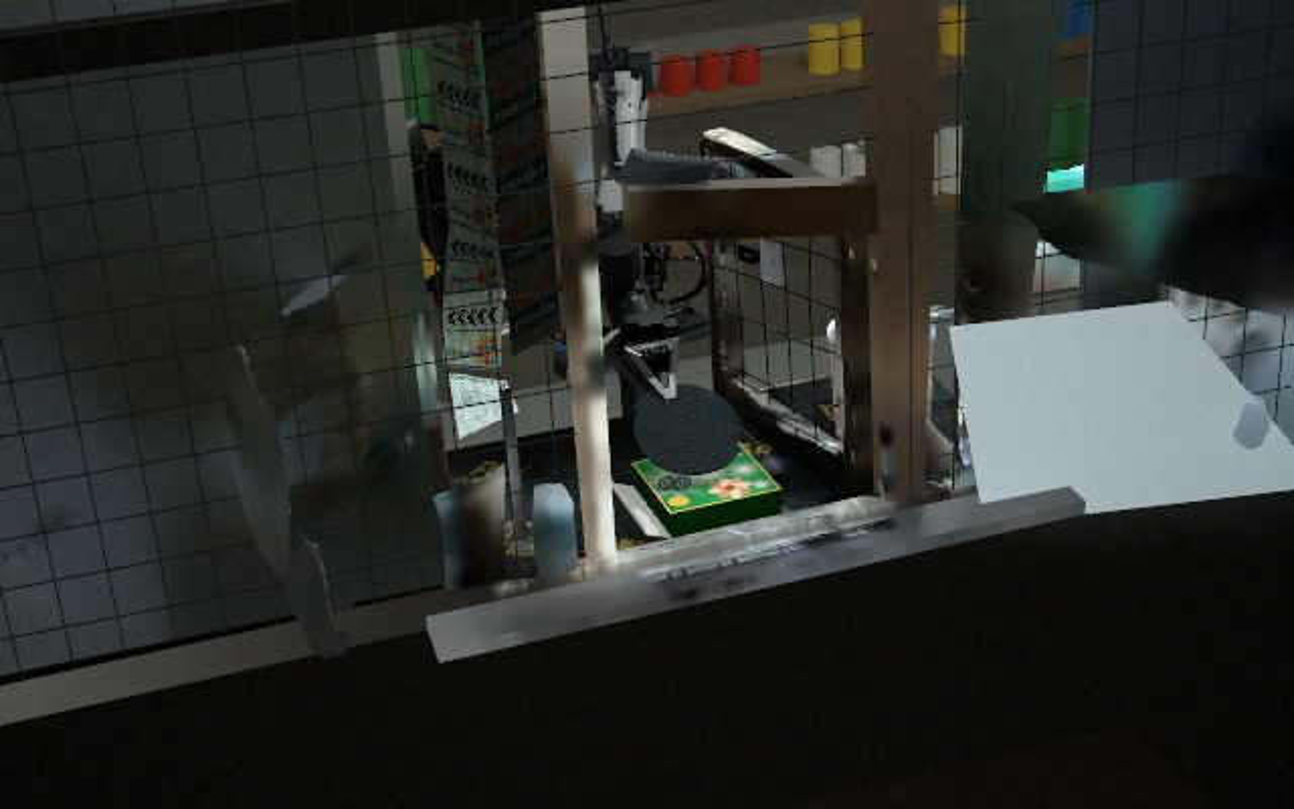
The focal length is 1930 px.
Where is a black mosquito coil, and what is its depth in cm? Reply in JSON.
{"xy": [672, 439], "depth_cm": 221.9}
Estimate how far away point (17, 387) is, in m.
1.865
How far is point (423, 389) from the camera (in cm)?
198.9
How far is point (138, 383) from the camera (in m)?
1.901
